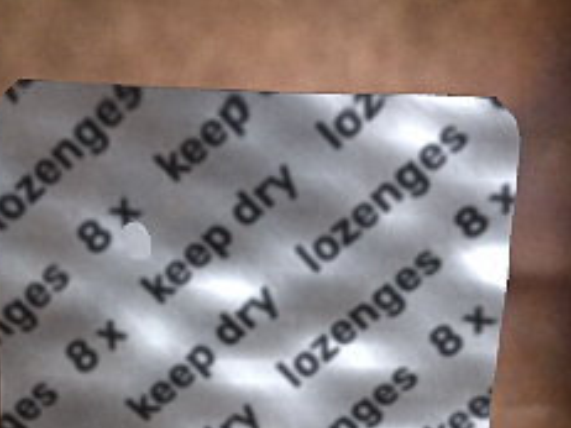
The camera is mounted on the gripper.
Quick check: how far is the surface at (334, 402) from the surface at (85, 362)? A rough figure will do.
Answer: 2 cm
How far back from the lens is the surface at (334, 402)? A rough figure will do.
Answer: 10 cm
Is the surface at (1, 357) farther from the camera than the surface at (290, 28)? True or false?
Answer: false
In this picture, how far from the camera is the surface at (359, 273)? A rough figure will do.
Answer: 10 cm
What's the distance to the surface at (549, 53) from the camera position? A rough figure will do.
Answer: 16 cm
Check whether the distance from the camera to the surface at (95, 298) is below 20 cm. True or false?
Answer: true
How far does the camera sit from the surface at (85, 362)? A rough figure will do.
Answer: 10 cm
